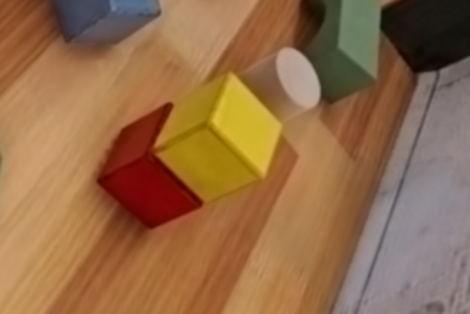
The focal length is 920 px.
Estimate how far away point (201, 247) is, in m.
0.363
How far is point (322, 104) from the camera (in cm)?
45.7
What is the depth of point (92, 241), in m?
0.328
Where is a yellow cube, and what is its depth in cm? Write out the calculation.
Position in the image: (201, 151)
Endpoints: (180, 179), (259, 100)
Apparent size = √((259 - 180)² + (179 - 100)²) = 112 px
Actual size ≈ 3.9 cm
Distance from the camera = focal length · actual size / apparent size = 920 · 3.9 / 112 = 32.0 cm
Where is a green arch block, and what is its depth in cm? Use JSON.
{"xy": [341, 71], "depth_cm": 44.0}
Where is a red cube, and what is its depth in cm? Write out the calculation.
Position in the image: (154, 180)
Endpoints: (129, 124), (160, 226)
Apparent size = √((160 - 129)² + (226 - 124)²) = 107 px
Actual size ≈ 4.0 cm
Distance from the camera = focal length · actual size / apparent size = 920 · 4.0 / 107 = 34.4 cm
